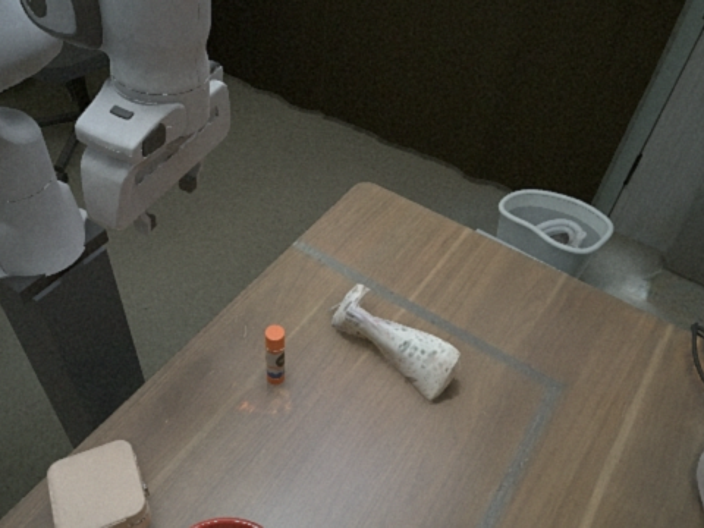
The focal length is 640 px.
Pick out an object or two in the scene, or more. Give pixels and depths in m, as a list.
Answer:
- patterned pouch (418,348): 0.879 m
- orange glue stick (275,376): 0.868 m

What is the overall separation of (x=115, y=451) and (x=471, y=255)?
631mm

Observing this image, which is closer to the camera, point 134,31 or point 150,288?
point 134,31

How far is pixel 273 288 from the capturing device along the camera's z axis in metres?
1.003

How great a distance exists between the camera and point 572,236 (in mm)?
2002

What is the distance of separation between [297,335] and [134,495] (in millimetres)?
324

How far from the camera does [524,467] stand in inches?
32.75

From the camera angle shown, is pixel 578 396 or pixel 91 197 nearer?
pixel 91 197

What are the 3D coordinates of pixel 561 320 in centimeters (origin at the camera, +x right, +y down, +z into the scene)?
(31.8, 8.6, 100.4)

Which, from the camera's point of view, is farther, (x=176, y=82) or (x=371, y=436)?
(x=371, y=436)

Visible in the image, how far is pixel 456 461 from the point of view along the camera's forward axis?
2.721ft

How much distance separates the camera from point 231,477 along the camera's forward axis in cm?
78.9

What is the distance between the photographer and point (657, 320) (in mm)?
1019

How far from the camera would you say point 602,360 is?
95.8 centimetres

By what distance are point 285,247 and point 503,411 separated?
4.870 feet

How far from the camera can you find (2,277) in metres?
0.942

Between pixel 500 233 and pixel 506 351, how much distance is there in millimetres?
1161

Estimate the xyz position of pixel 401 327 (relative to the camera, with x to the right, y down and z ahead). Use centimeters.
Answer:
(6.7, 8.8, 89.4)
